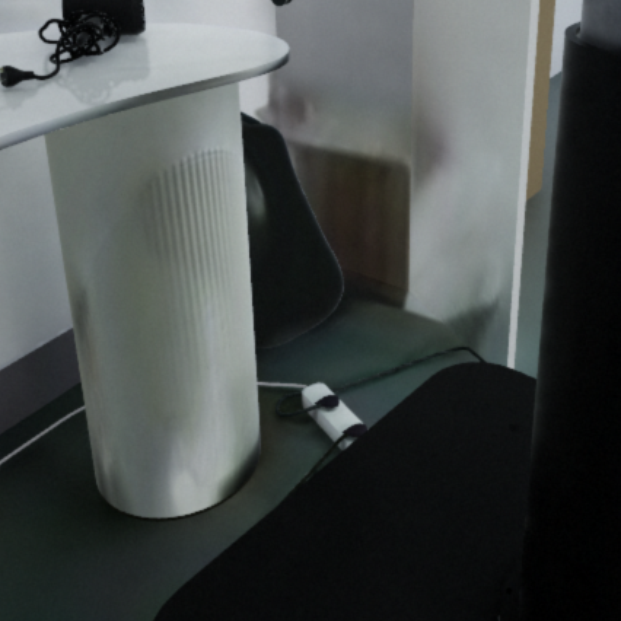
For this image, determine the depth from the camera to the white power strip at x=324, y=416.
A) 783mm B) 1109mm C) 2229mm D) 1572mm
D) 1572mm
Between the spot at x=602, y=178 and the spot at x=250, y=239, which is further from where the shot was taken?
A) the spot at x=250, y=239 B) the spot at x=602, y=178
A) the spot at x=250, y=239
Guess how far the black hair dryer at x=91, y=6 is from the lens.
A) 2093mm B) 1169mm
B) 1169mm
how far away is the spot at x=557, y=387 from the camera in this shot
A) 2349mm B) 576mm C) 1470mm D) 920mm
B) 576mm
